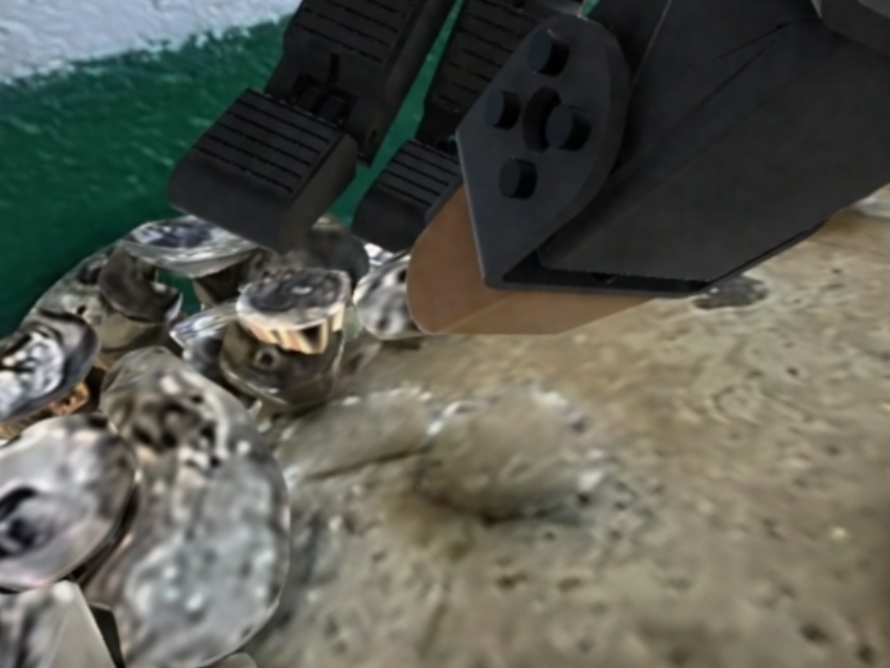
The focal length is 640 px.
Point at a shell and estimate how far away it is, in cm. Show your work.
Pixel: (161, 306)
Opposite edges: (102, 267), (170, 319)
Span in pixels = √((170 − 102)² + (319 − 267)²) = 86 px
Real span ≈ 3.0 cm
Depth = focal length × real span ÷ span in pixels = 640 × 3.0 ÷ 86 = 22.3 cm
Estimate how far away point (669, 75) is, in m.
0.051
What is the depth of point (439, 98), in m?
0.149
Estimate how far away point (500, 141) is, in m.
0.066
